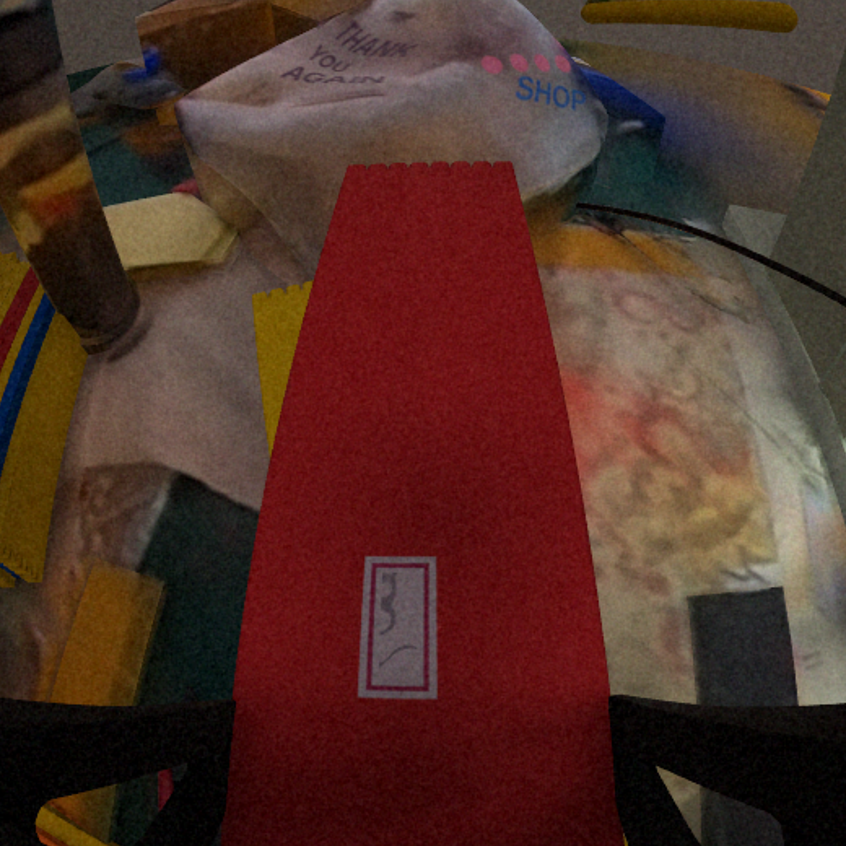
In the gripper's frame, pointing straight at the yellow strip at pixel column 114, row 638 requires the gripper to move down.
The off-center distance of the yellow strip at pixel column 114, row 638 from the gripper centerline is 13.9 cm to the left.
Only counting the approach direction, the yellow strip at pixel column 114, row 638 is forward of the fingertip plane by 9.7 cm.
